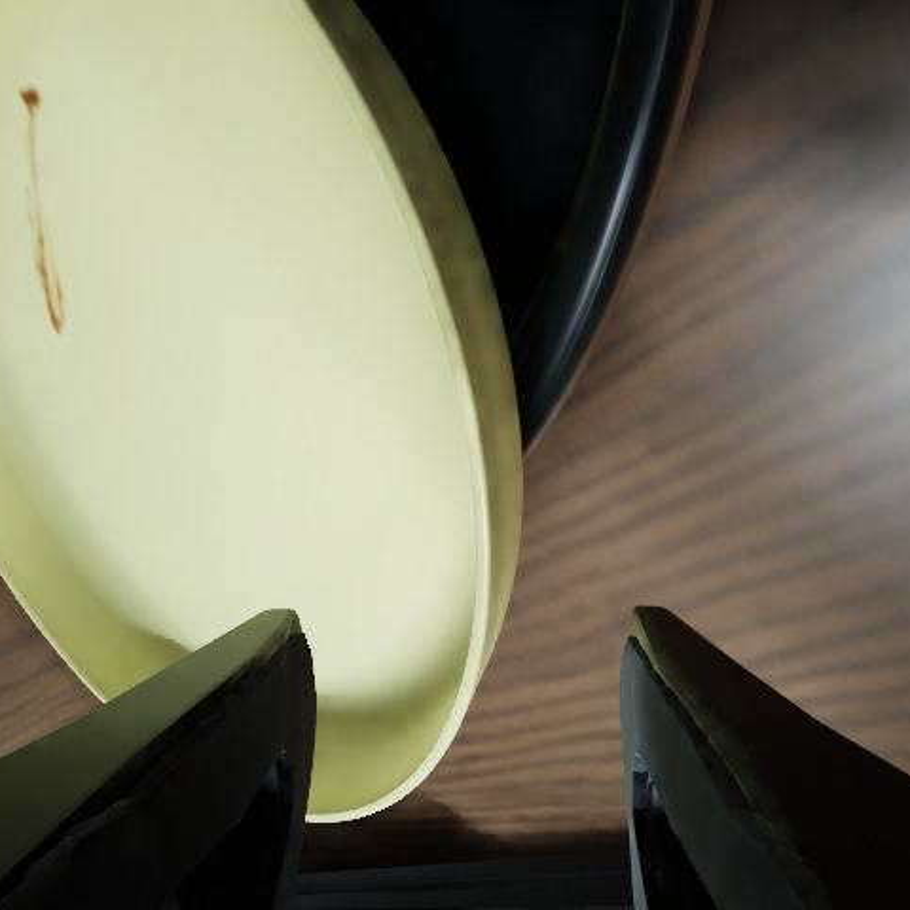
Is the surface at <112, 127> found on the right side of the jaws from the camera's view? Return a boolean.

False

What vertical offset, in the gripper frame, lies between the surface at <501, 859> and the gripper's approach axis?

Jog 15.8 cm down.

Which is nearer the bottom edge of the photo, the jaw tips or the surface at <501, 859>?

The surface at <501, 859> is closer to the bottom edge than the jaw tips.

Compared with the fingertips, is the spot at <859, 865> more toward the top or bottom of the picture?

The spot at <859, 865> is closer to the bottom edge than the fingertips.

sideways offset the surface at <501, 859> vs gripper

Close to 0.4 cm to the right.

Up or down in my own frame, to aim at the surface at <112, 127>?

That's a move up.

